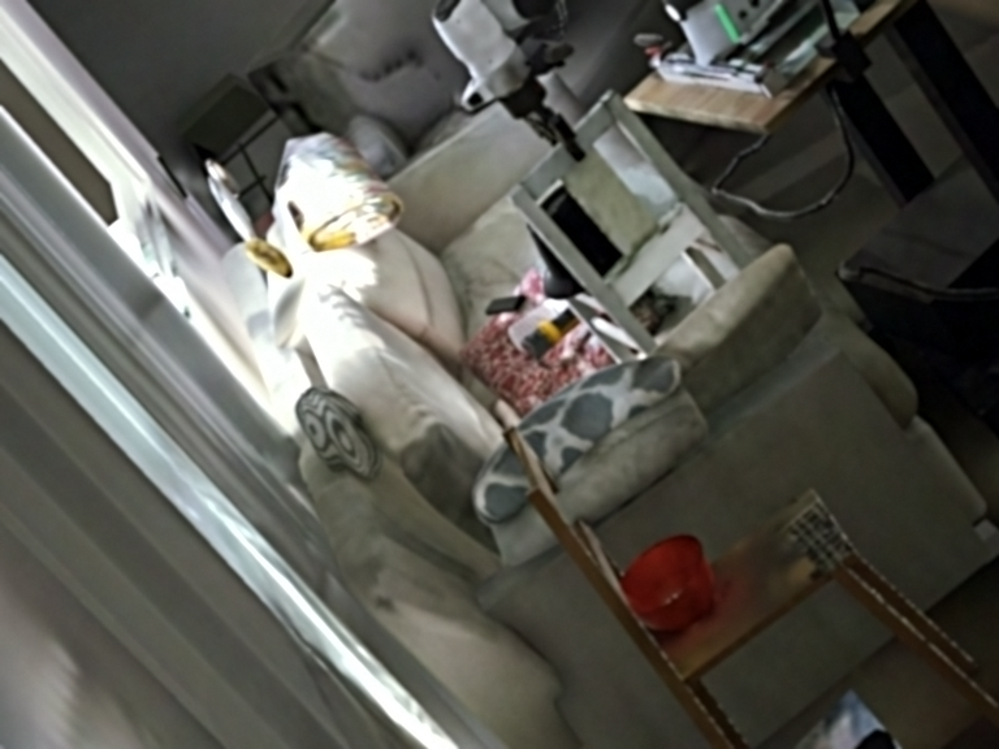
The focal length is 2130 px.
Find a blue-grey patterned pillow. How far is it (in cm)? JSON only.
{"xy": [640, 406], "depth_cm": 342.6}
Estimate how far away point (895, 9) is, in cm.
376.4
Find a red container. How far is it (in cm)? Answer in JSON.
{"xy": [671, 602], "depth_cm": 327.4}
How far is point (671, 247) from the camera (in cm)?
375.8
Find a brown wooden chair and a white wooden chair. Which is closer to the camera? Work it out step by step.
Brown wooden chair: pixel (773, 580), depth ≈ 329.5 cm
White wooden chair: pixel (670, 208), depth ≈ 377.0 cm
Comparison: 329.5 < 377.0
Answer: brown wooden chair
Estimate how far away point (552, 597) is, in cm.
353.3
